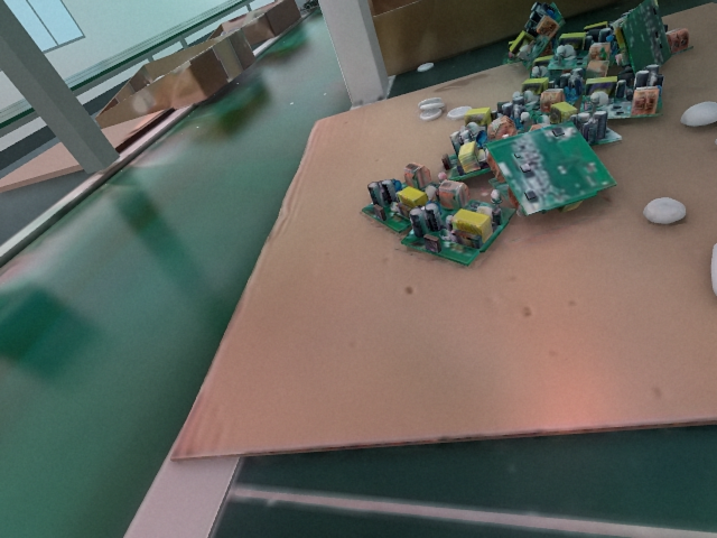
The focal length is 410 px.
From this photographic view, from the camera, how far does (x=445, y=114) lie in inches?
14.14

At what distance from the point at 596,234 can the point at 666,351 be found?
69mm

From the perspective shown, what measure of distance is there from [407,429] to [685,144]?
0.218 m

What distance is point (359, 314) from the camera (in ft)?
0.676

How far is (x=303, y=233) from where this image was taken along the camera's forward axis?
283mm

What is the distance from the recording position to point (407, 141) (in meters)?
0.342

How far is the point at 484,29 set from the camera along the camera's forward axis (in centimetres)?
46.8

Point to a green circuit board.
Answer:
[521, 161]

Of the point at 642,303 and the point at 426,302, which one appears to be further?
the point at 426,302

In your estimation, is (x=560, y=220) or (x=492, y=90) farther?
(x=492, y=90)

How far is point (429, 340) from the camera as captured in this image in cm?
18.0

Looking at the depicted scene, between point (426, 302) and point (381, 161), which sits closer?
point (426, 302)

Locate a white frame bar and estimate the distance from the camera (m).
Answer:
(353, 64), 0.429 m

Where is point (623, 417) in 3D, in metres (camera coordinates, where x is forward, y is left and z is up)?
(0.132, -0.085, -0.047)

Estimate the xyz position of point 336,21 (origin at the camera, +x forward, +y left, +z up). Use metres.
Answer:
(0.406, 0.021, 0.242)

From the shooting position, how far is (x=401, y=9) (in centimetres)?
45.1

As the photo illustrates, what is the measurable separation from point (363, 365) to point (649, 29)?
306mm

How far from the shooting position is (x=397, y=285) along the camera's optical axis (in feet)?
0.700

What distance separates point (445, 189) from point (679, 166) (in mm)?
119
